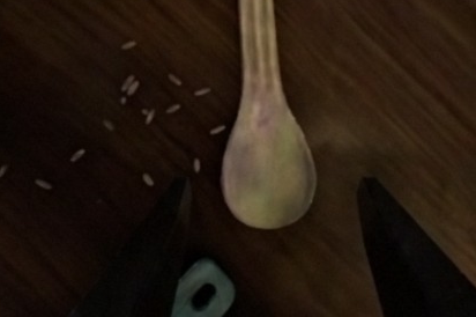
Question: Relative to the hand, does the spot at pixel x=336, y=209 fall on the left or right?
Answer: right

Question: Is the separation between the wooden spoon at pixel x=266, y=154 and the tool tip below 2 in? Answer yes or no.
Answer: Yes.

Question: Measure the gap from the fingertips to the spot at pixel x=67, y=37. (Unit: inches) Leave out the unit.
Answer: 3.8

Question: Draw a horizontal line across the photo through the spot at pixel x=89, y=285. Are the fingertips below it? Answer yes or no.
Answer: No.

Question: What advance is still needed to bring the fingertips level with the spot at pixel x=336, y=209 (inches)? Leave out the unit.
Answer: 0.3

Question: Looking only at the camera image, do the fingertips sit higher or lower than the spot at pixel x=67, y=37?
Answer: Lower.

